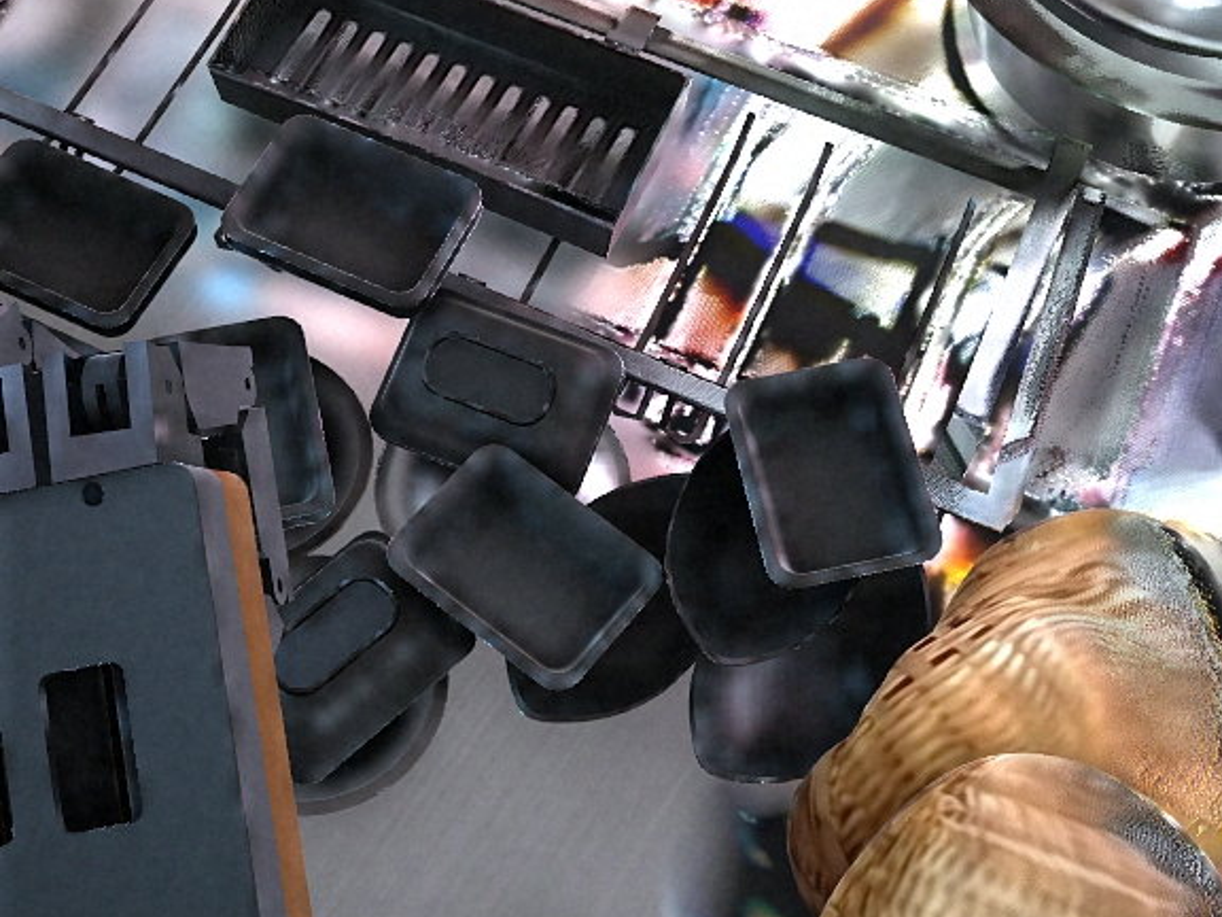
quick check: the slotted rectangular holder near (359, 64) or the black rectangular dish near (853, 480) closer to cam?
the black rectangular dish
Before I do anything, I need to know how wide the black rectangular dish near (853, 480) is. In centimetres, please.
approximately 6.8 cm
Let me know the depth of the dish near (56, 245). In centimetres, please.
approximately 86.5 cm
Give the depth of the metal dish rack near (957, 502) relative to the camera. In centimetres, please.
approximately 80.9 cm
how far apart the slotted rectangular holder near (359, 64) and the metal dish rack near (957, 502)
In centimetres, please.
approximately 35.0 cm
